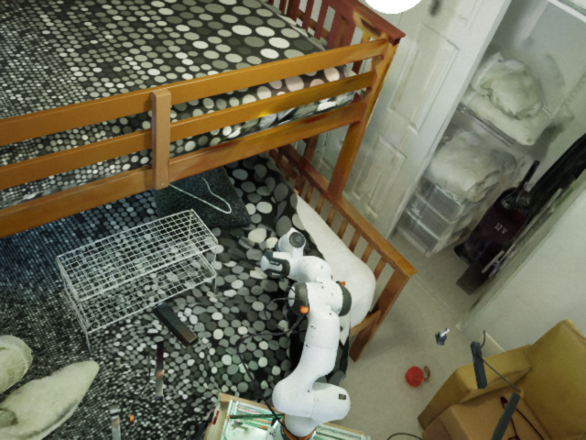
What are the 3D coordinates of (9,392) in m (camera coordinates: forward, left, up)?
(1.790, 1.024, -0.623)

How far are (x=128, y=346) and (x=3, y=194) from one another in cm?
83.1

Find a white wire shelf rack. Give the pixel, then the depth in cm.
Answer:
[65,291], 193.0 cm

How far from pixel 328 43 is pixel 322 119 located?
429 mm

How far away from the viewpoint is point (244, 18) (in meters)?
2.199

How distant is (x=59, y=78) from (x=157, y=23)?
0.551 meters

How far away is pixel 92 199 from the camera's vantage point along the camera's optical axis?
1604mm

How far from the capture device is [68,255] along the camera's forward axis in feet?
7.316

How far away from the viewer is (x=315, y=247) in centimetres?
246.6

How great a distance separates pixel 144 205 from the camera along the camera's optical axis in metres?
2.498

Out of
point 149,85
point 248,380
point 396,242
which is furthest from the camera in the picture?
point 396,242

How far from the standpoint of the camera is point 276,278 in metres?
2.369

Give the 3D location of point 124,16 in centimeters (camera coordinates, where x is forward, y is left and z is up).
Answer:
(201.0, 68.1, 82.2)

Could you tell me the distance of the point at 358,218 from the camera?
255.6 centimetres

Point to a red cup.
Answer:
[415, 379]

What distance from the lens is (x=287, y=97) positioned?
6.110 feet

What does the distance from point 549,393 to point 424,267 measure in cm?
136.8

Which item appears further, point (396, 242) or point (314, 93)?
point (396, 242)

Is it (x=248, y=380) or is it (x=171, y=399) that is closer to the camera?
(x=171, y=399)
